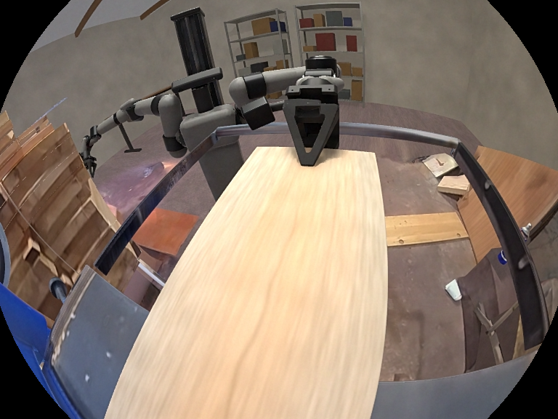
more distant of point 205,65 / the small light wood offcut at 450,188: the small light wood offcut at 450,188
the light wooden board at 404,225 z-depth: 45 inches
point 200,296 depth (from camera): 5 inches
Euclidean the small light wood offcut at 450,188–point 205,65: 66 inches
